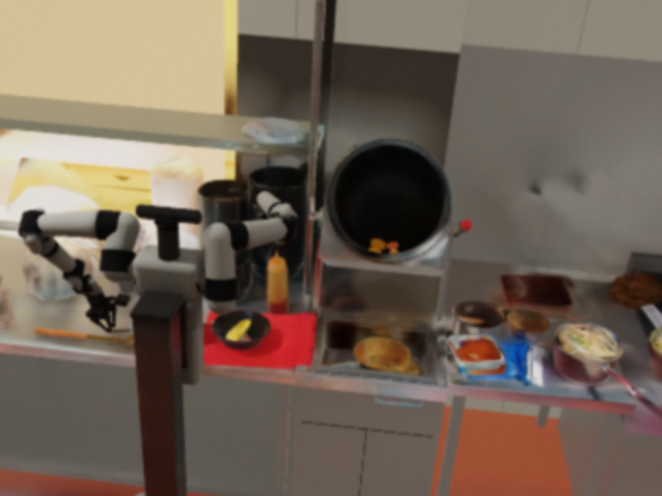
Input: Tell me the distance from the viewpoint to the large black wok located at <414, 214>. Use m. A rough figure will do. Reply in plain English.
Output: 2.9 meters, roughly.
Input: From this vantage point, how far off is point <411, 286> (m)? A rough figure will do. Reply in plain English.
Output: 3.1 meters from the camera.
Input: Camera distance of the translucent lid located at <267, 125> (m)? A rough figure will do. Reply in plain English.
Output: Roughly 2.8 meters from the viewpoint.
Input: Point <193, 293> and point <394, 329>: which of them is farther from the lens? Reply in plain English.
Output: Point <394, 329> is deeper.
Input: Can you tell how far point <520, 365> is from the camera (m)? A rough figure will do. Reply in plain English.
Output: Around 2.6 meters.
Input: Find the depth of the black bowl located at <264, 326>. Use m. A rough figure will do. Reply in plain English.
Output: Around 2.7 meters.
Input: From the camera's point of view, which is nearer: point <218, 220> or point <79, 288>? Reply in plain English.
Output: Point <79, 288> is closest.
